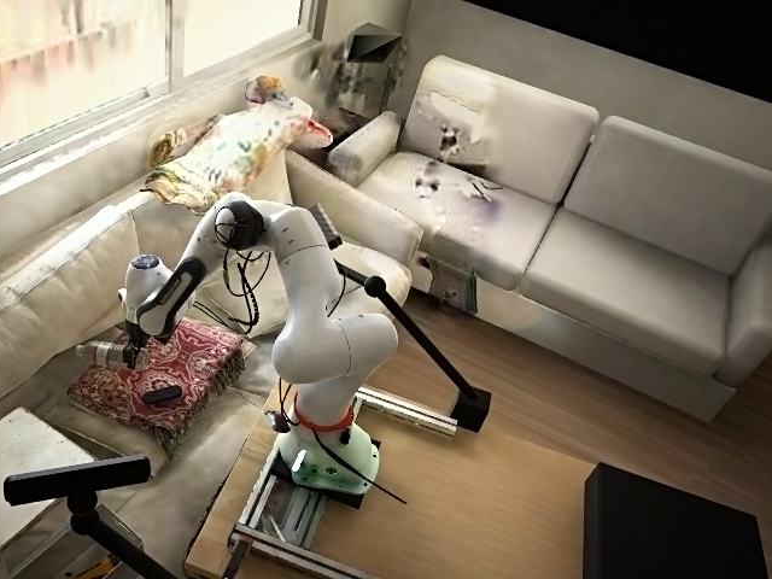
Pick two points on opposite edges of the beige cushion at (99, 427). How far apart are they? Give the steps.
Actual size ≈ 36.3 cm
Edge pixels: (56, 405), (165, 462)
Size in pixels = √((165 - 56)² + (462 - 405)²) = 123 px
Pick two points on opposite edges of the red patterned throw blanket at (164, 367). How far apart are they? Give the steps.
Actual size ≈ 40.0 cm
Edge pixels: (120, 426), (198, 323)
Size in pixels = √((198 - 120)² + (426 - 323)²) = 129 px
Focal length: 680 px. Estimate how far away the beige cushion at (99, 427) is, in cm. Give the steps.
Depth = focal length × actual size / size in pixels = 680 × 36.3 / 123 = 200.7 cm
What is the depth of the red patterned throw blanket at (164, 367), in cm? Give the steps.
Depth = focal length × actual size / size in pixels = 680 × 40.0 / 129 = 210.9 cm
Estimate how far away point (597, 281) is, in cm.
283.0
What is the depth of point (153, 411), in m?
1.909
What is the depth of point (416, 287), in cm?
317.3
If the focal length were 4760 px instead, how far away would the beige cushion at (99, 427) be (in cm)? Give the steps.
Depth = focal length × actual size / size in pixels = 4760 × 36.3 / 123 = 1404.8 cm
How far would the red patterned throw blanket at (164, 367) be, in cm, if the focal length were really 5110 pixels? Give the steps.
Depth = focal length × actual size / size in pixels = 5110 × 40.0 / 129 = 1584.5 cm
